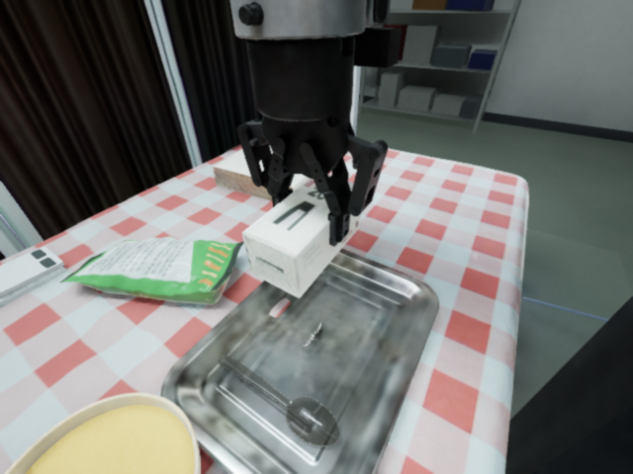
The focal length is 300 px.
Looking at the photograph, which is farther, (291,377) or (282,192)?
(282,192)

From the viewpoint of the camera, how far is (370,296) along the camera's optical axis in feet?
1.13

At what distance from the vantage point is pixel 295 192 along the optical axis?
1.014ft

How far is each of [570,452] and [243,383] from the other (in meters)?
0.39

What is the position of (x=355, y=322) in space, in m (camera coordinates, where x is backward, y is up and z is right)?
(-0.318, -0.091, 0.042)

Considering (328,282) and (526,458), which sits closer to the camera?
(328,282)

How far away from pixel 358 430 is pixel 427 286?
17.3 centimetres

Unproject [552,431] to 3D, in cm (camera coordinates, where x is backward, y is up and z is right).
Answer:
(-40.5, -26.3, 32.0)

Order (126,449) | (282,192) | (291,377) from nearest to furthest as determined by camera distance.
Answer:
(126,449), (291,377), (282,192)

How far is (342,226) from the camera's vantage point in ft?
0.90

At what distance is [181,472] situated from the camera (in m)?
0.18

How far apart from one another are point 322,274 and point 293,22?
0.27 meters

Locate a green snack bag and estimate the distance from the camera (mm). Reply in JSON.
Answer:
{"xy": [172, 275], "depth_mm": 326}

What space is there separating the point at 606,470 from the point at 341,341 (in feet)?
1.11

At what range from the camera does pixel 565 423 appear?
0.38 metres

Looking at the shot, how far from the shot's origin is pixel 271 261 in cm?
26.1

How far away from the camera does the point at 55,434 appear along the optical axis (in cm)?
19.4

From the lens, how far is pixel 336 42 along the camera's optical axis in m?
0.18

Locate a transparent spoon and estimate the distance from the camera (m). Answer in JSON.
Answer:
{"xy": [303, 409], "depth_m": 0.247}
